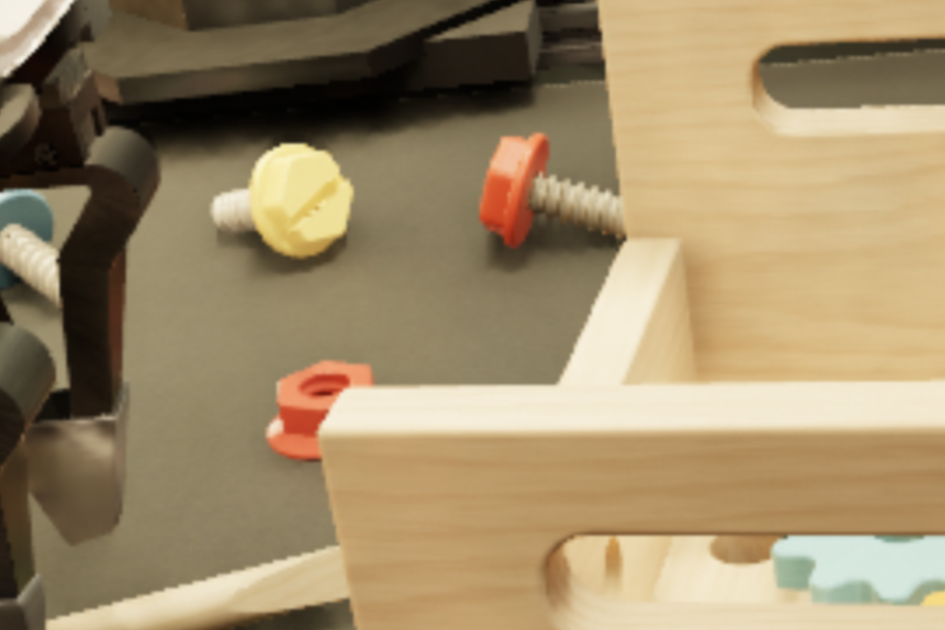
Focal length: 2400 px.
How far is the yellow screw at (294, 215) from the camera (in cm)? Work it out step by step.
Actual size ≈ 3.2 cm
Endpoints: (255, 170), (323, 248)
Apparent size = √((323 − 255)² + (248 − 170)²) = 103 px
Depth = focal length × actual size ÷ apparent size = 2400 × 3.2 ÷ 103 = 74.6 cm
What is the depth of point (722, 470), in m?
0.331
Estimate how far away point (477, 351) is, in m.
0.647
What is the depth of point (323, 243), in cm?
71.9
